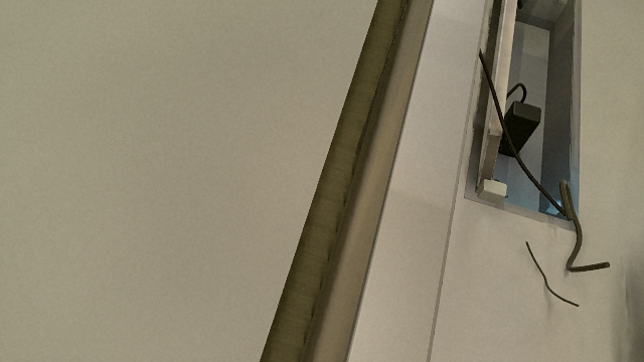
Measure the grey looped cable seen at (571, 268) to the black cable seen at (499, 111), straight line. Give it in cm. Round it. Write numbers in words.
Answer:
Twenty centimetres
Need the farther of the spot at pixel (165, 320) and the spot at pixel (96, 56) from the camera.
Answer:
The spot at pixel (96, 56)
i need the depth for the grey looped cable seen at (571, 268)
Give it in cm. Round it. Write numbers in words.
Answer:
Sixty-nine centimetres
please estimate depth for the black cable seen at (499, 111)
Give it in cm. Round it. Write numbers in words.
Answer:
Sixty-seven centimetres
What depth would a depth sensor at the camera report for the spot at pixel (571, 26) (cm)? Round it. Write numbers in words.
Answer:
Ninety-eight centimetres
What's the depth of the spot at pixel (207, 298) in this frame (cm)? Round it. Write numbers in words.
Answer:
Seventy-three centimetres
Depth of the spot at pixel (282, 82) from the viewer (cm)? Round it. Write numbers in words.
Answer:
Ninety-four centimetres
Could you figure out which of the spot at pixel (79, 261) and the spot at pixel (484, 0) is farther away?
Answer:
The spot at pixel (79, 261)
